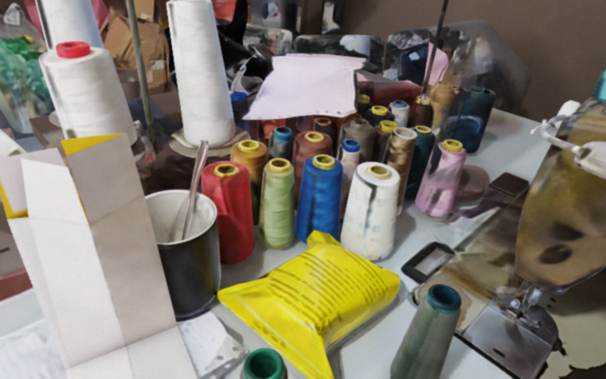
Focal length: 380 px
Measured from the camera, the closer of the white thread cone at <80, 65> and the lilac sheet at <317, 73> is the white thread cone.
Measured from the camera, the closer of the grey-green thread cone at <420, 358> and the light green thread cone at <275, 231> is the grey-green thread cone.
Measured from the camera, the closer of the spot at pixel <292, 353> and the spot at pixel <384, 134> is the spot at pixel <292, 353>.
